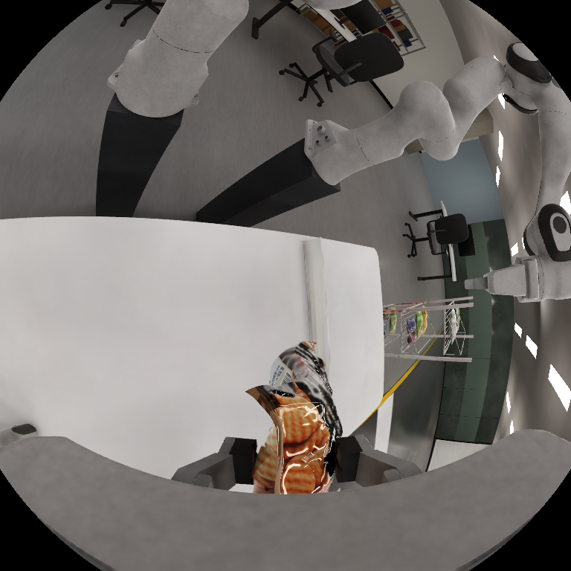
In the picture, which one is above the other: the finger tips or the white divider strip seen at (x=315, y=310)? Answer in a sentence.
In the picture, the white divider strip seen at (x=315, y=310) is above the finger tips.
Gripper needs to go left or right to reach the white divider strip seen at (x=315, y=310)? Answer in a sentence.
From the hand's current position, the white divider strip is to the right.
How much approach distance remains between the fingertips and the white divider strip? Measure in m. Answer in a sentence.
The gripper's remaining advance to be level with the white divider strip is 0.405 m.
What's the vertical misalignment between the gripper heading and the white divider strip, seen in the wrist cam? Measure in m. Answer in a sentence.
In gripper coordinates, the vertical delta from the gripper's pointing axis to the white divider strip is 0.063 m up.
